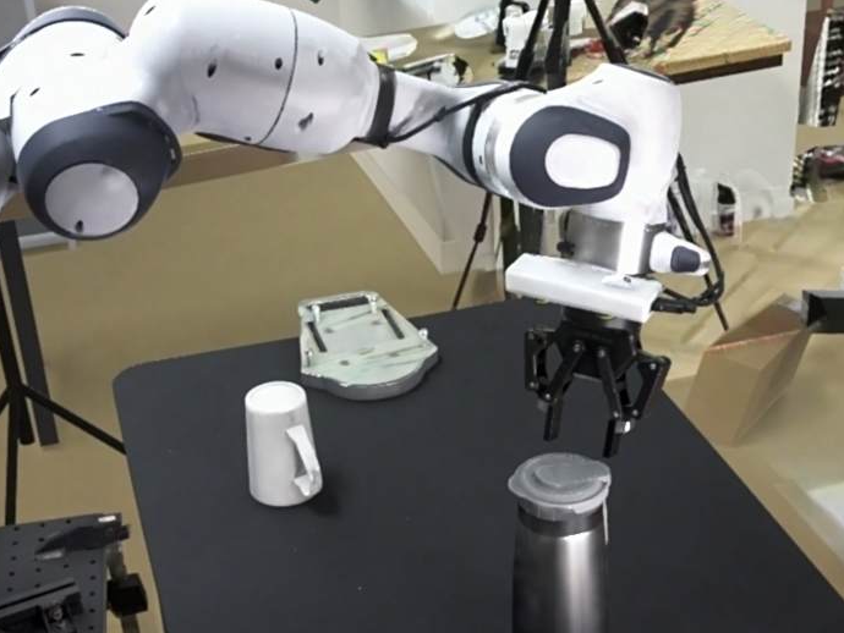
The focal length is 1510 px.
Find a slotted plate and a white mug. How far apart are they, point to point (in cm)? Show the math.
Slotted plate: at (346, 345), depth ≈ 206.9 cm
White mug: at (289, 464), depth ≈ 174.9 cm
Gap in the image plane ≈ 15.6 cm
Depth gap = 206.9 - 174.9 = 32.0 cm
Total distance = √(gap in the image plane² + depth gap²) = √(15.6² + 32.0²) = 35.6 cm
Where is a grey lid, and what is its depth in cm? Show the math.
Pixel: (549, 473)
Edges: (516, 470), (607, 490)
Size in the image = √((607 - 516)² + (490 - 470)²) = 93 px
True size ≈ 8.8 cm
Depth = focal length · true size / size in the image = 1510 · 8.8 / 93 = 142.9 cm
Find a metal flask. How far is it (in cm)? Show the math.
Pixel: (546, 562)
Edges: (512, 601), (608, 601)
Size in the image = 608 - 512 = 96 px
True size ≈ 9.1 cm
Depth = focal length · true size / size in the image = 1510 · 9.1 / 96 = 143.1 cm
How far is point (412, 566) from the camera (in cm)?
166.3
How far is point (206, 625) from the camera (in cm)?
158.9
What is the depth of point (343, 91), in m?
1.174
